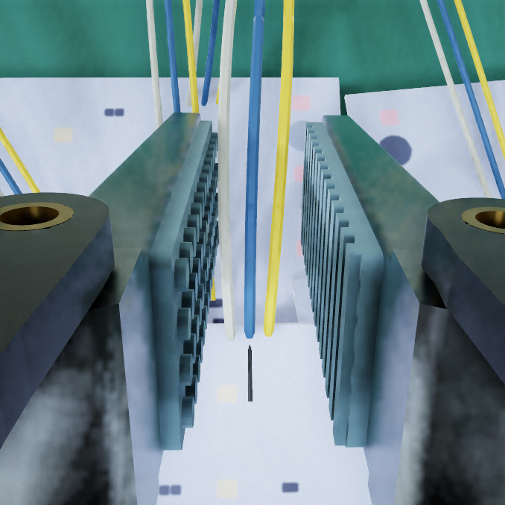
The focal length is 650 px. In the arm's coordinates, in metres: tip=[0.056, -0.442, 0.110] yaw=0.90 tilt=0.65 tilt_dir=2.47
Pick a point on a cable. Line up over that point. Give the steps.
Cable: pixel (495, 117)
Going straight down, the gripper lands at: (260, 216)
Offset right in the picture ≈ 0.047 m
Offset up in the picture ≈ 0.019 m
Picture right, in the arm's axes = (cos(yaw), sin(yaw)) = (cos(0.90), sin(0.90)) = (0.622, 0.783)
Picture up, in the arm's axes = (-sin(yaw), cos(yaw)) = (-0.783, 0.622)
Move = offset right · picture right + offset up · picture up = 0.047 · (0.622, 0.783) + 0.019 · (-0.783, 0.622) = (0.014, 0.049) m
Target = tip + move = (0.056, -0.442) + (0.014, 0.049) = (0.070, -0.393) m
Distance to move = √(0.014² + 0.049²) = 0.051 m
Already lined up (within 0.02 m)? 0.051 ≥ 0.02, so no
